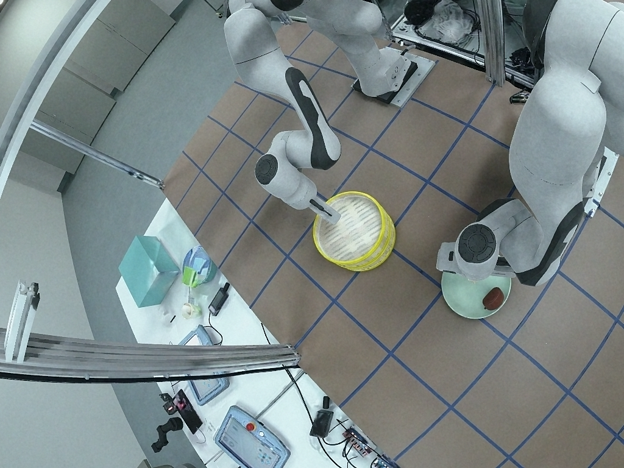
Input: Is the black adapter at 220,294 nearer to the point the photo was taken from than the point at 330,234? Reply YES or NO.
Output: NO
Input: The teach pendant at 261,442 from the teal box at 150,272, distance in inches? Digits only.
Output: 36.0
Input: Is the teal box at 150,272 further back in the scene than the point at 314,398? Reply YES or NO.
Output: YES
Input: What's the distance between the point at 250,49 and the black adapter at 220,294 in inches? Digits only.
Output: 39.4
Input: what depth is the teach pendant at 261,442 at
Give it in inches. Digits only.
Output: 40.8
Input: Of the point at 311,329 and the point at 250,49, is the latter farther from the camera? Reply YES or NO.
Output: NO
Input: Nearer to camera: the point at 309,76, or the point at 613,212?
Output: point at 613,212
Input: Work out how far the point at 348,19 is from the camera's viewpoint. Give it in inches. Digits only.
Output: 29.7
